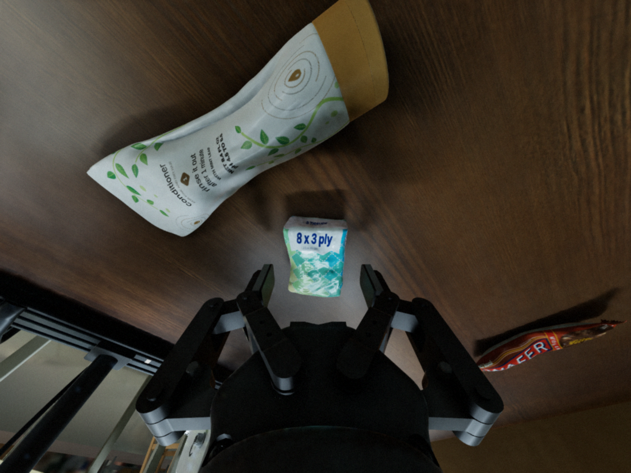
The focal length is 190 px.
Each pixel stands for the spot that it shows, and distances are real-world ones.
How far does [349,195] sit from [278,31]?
0.113m

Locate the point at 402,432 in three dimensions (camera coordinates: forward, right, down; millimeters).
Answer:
(64, 29, 65)

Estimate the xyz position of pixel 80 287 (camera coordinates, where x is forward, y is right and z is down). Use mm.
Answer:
(222, -273, 60)

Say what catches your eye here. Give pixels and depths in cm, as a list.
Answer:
- white tube bottle [174,165]: 12.2 cm
- red packet [505,359]: 26.5 cm

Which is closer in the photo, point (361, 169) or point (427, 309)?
point (427, 309)

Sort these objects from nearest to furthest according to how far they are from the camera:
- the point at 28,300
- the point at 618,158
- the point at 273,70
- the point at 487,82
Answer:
1. the point at 273,70
2. the point at 487,82
3. the point at 618,158
4. the point at 28,300

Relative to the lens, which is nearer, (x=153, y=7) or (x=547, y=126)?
(x=153, y=7)

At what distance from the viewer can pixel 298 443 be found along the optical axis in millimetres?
43

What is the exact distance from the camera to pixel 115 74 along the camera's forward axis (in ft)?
0.401

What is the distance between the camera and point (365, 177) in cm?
15.7

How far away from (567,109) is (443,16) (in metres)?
0.112

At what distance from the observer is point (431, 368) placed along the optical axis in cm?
8.9

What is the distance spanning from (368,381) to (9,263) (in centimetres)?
36.8

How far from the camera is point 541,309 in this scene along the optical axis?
0.247 m

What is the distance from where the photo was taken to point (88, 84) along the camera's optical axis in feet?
0.409

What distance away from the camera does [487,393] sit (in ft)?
0.235

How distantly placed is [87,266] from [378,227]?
308 millimetres

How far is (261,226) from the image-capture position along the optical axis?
18.1 centimetres
